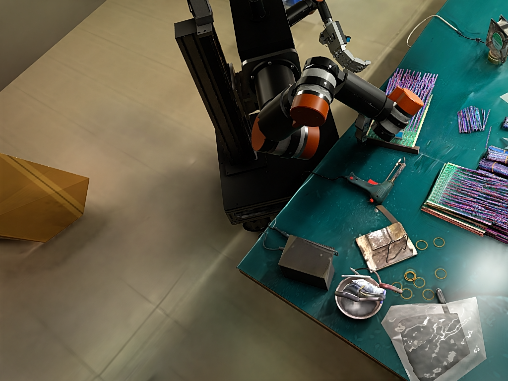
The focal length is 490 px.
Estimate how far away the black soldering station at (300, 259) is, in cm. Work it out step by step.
Physical span ~ 16.8 cm
Endpoints: (282, 254), (334, 270)
Span in pixels = sqrt((334 - 282)**2 + (270 - 254)**2) = 54 px
Distance = focal length * physical span / span in pixels = 490 * 16.8 / 54 = 152.4 cm
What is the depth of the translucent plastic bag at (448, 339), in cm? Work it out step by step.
Physical span ~ 23.3 cm
Endpoints: (394, 346), (483, 336)
Span in pixels = sqrt((483 - 394)**2 + (346 - 336)**2) = 90 px
Distance = focal length * physical span / span in pixels = 490 * 23.3 / 90 = 126.9 cm
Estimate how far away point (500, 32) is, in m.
1.735
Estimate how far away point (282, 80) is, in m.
1.548
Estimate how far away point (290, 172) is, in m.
2.170
